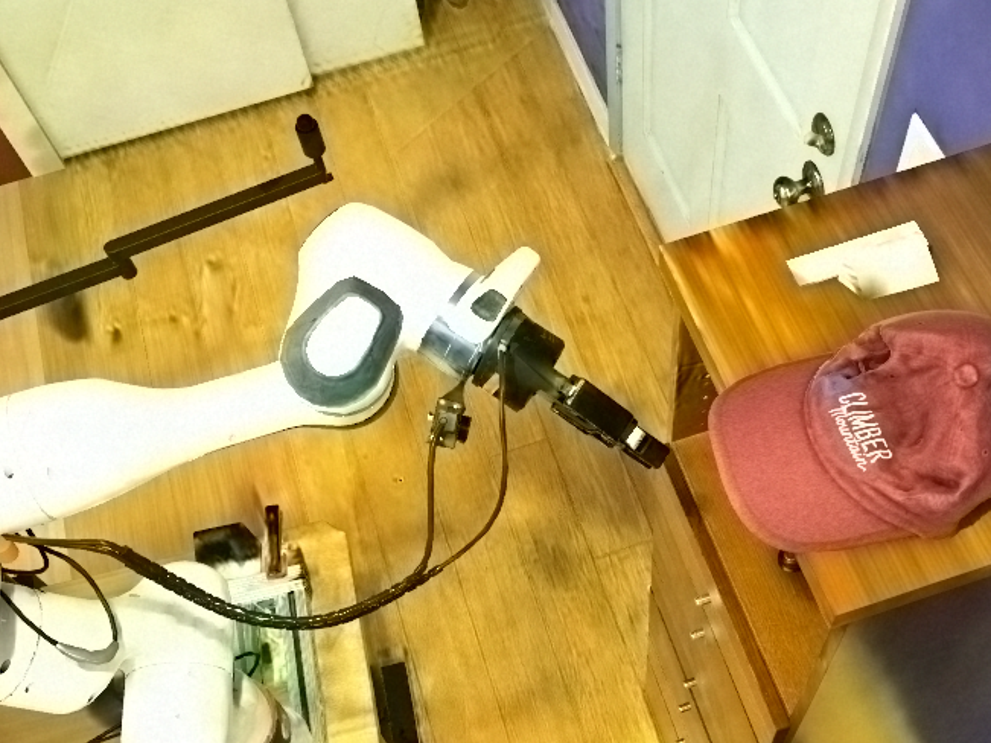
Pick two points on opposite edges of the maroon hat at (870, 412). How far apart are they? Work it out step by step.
Real size ≈ 15.7 cm
Edge pixels: (843, 345), (919, 535)
Apparent size = √((919 − 843)² + (535 − 345)²) = 205 px
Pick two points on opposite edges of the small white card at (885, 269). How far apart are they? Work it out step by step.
Real size ≈ 7.6 cm
Edge pixels: (841, 283), (930, 255)
Apparent size = √((930 − 841)² + (283 − 255)²) = 93 px
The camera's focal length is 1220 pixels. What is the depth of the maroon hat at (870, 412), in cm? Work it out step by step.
Depth = focal length × real size / apparent size = 1220 × 15.7 / 205 = 93.4 cm
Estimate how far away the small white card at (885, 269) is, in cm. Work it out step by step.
Depth = focal length × real size / apparent size = 1220 × 7.6 / 93 = 99.7 cm
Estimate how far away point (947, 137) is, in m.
1.392
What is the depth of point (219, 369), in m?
2.829
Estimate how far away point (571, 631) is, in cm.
245.5
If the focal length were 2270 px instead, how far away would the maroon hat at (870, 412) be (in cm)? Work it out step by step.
Depth = focal length × real size / apparent size = 2270 × 15.7 / 205 = 173.8 cm
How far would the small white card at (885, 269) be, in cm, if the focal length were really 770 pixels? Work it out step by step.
Depth = focal length × real size / apparent size = 770 × 7.6 / 93 = 62.9 cm
